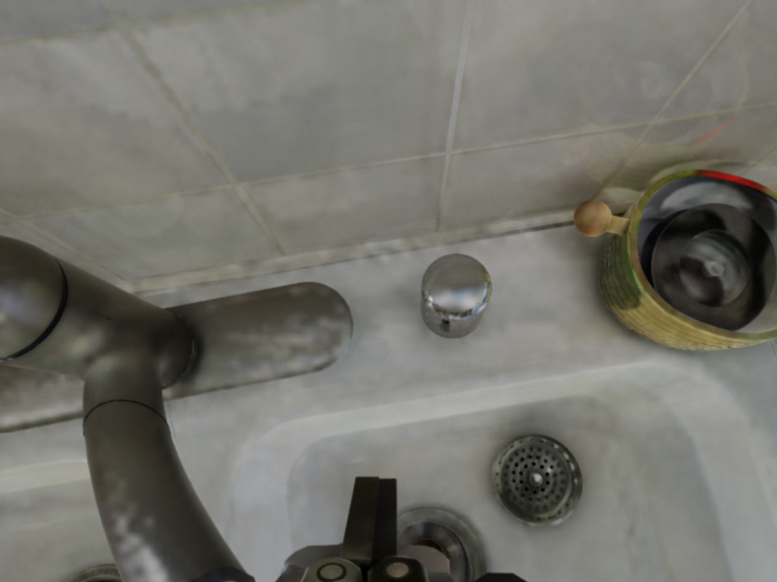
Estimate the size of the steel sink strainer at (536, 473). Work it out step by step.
True span: about 8.3 cm
Endpoints: (536, 434), (536, 527)
Span in pixels = 527 - 434 = 93 px
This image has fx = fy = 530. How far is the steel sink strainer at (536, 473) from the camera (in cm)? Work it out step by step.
Distance from the camera = focal length * true span / span in pixels = 530 * 8.3 / 93 = 47.3 cm
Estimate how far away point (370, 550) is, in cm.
11.4
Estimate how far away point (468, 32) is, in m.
0.195
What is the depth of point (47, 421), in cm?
34.6
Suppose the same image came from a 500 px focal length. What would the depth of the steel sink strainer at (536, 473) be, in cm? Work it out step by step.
Distance from the camera = focal length * true span / span in pixels = 500 * 8.3 / 93 = 44.6 cm
